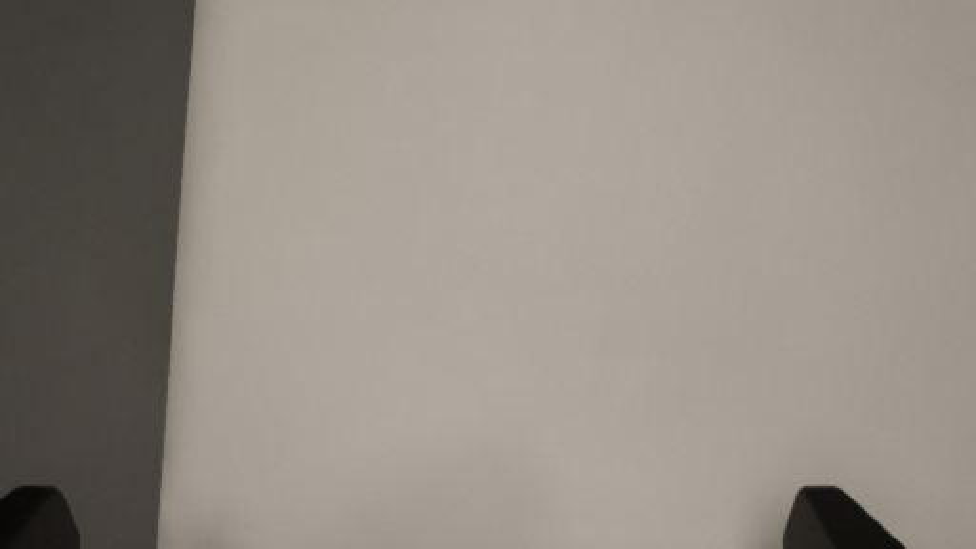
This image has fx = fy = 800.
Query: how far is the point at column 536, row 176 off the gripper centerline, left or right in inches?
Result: Laterally, the point at column 536, row 176 lies away from the gripper tips by 0.5 inches right.
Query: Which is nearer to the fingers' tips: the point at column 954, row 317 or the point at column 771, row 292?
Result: Of the two candidates, the point at column 954, row 317 and the point at column 771, row 292, the one nearest the TCP is the point at column 771, row 292.
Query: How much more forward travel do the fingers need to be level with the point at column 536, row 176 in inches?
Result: The forward distance from the fingertips along the gripper's axis to the point at column 536, row 176 is 2.0 inches.
